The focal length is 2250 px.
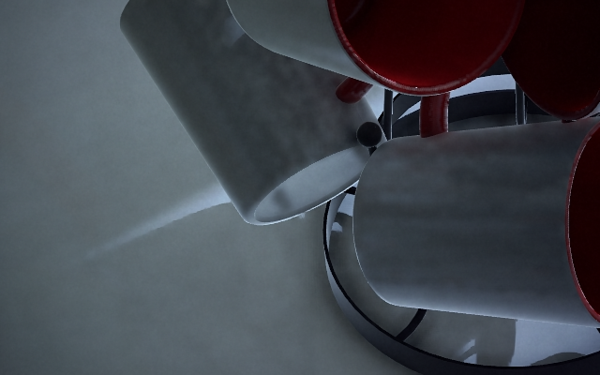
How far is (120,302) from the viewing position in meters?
1.129

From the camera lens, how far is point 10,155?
1211mm

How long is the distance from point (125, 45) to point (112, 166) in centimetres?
9.6

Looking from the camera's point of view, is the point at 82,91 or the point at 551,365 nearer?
the point at 551,365

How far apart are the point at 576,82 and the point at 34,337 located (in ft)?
1.154

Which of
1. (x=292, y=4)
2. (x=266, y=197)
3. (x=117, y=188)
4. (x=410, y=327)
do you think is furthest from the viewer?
(x=117, y=188)

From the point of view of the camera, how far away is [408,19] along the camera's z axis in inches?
36.11

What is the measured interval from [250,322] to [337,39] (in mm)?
311

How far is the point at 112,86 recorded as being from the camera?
1241mm

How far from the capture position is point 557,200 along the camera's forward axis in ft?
2.933

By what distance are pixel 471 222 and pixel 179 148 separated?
31.5 cm

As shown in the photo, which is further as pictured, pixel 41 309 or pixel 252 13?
pixel 41 309

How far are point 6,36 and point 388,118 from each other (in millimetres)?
278

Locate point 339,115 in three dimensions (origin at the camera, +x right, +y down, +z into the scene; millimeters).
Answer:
(17, -31, 985)

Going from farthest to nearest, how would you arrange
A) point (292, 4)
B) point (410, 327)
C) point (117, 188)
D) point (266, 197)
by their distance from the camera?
point (117, 188) > point (410, 327) > point (266, 197) > point (292, 4)

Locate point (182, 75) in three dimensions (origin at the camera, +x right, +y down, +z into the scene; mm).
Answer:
(-52, -50, 999)

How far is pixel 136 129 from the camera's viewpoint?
121.6cm

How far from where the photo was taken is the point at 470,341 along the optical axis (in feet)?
3.581

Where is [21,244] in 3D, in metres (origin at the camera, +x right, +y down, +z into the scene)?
(-0.144, 0.029, 1.164)

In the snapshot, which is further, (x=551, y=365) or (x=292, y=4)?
(x=551, y=365)

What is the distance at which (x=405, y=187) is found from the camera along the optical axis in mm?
946

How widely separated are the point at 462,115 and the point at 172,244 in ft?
0.560

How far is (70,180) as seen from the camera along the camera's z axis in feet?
3.914
